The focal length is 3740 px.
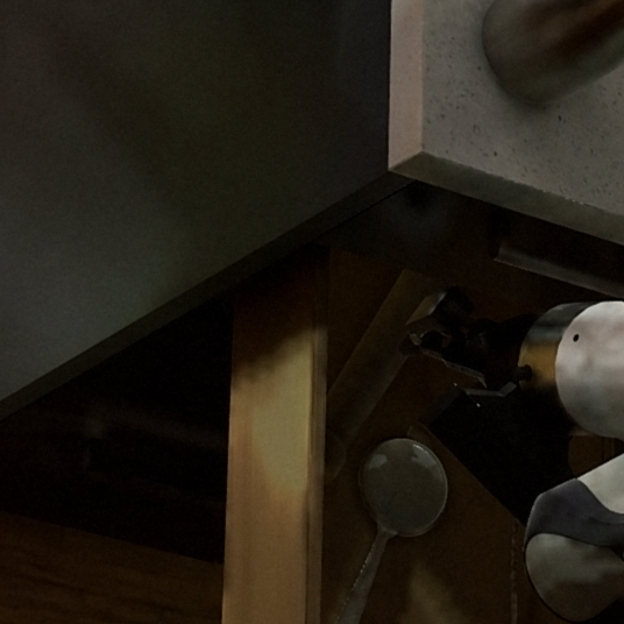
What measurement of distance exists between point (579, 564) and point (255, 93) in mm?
507

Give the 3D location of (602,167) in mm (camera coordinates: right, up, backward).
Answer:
(194, 97, -2503)

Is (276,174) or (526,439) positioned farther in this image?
(276,174)

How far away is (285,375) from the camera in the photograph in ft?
8.60

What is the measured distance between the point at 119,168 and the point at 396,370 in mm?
275

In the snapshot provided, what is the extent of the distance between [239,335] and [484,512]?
9.08 inches

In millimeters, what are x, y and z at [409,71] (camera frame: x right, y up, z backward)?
(64, 157, -2451)

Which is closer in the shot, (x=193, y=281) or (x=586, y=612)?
(x=586, y=612)

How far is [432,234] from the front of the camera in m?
2.58

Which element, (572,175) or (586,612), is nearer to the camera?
(586,612)

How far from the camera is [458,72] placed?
2455mm

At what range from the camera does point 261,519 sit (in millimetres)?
2603

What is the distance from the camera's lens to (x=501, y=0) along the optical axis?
2.47 metres

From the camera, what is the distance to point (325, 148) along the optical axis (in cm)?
256.1

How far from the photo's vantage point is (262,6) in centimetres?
268.3

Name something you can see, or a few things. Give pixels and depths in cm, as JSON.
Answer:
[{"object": "small strainer", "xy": [403, 490], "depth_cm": 268.0}, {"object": "metal container", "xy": [558, 47], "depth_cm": 242.3}]

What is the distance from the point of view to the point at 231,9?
272.2cm

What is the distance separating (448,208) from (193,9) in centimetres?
33.1
